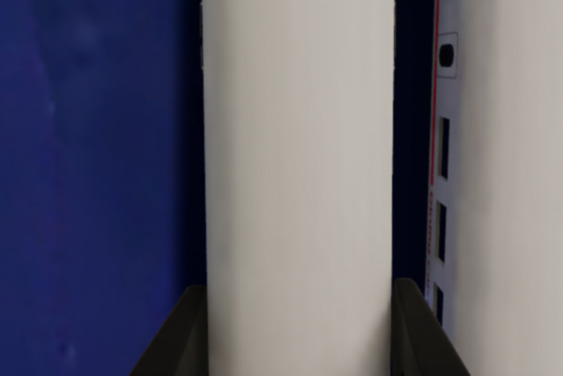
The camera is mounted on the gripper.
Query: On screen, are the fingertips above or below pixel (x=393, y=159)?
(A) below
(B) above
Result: A
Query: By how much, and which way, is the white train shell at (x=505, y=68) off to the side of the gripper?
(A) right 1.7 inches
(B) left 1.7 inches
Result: A
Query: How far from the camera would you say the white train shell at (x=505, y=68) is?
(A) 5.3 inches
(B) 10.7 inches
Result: A
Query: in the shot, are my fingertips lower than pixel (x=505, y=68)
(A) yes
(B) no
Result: A
